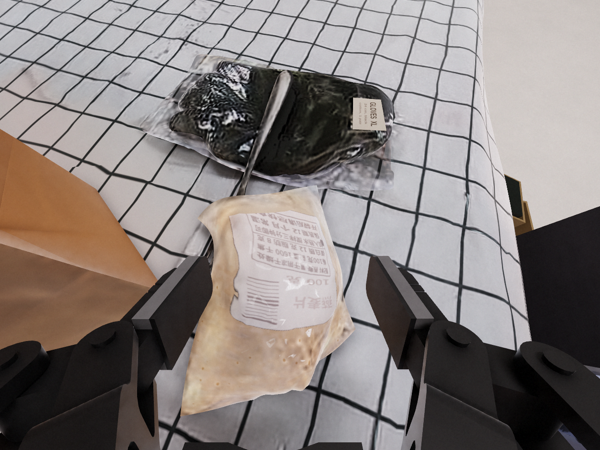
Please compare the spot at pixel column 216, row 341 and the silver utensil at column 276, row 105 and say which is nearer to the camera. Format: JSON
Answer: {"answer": "spot at pixel column 216, row 341"}
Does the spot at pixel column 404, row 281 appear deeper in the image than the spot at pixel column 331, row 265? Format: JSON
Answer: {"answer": false}
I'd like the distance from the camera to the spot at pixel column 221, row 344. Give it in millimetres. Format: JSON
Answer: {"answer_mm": 112}
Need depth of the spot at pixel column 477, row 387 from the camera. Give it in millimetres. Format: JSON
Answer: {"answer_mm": 45}
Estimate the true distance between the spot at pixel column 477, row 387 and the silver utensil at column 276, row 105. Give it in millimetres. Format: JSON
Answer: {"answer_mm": 201}
